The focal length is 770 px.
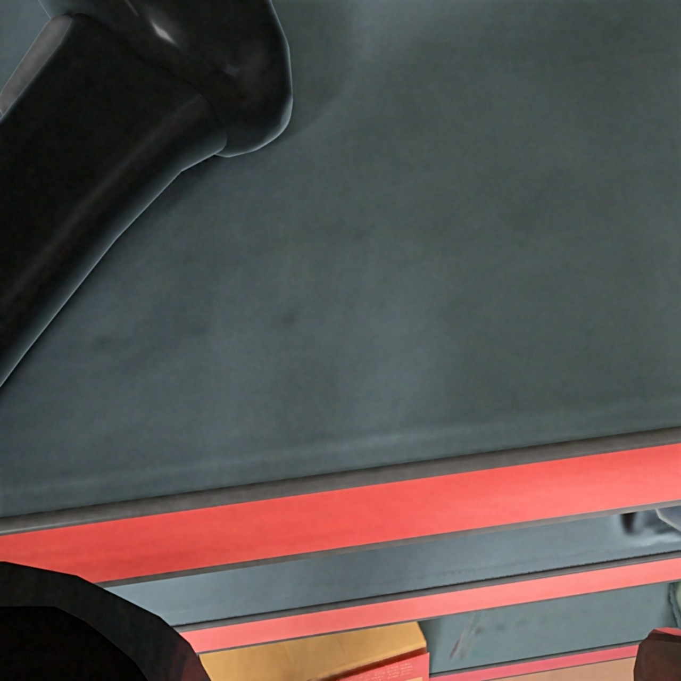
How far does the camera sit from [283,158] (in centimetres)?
23.6

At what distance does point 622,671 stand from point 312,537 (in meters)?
0.964

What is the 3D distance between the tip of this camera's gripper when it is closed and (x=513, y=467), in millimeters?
83

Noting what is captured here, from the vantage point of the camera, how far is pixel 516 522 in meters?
0.211

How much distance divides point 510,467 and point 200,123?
11.9 cm

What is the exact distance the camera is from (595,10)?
26.6cm

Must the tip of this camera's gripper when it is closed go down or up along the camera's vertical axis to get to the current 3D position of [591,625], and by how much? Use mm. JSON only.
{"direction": "down", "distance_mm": 278}

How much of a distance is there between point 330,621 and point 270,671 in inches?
9.40

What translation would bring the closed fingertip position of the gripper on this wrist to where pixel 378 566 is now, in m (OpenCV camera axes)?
(0.018, 0.095, 0.357)

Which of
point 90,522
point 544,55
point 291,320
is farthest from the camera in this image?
point 544,55

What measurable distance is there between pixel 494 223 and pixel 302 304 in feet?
0.205

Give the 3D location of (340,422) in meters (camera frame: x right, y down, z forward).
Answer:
(0.000, 0.021, 0.201)

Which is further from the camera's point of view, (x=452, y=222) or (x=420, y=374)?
(x=452, y=222)

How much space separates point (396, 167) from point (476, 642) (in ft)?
2.469

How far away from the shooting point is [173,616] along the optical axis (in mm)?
467

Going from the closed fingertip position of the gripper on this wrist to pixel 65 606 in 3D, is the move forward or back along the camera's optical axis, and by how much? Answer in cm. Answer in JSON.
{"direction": "back", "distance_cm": 10.9}

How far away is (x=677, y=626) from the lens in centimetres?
87.8

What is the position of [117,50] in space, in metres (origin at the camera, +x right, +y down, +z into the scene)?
(-0.055, -0.072, 0.191)

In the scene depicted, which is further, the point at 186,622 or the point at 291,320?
the point at 186,622

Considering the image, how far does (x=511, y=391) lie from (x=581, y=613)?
30.40 inches

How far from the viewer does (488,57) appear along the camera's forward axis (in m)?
0.256

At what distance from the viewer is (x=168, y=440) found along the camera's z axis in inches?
7.79

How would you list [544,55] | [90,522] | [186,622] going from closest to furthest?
[90,522] → [544,55] → [186,622]

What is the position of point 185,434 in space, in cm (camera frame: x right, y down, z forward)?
(-4.0, 2.4, 19.9)

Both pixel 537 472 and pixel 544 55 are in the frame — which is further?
pixel 544 55

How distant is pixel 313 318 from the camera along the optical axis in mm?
213

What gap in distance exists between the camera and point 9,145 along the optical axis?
18.3cm
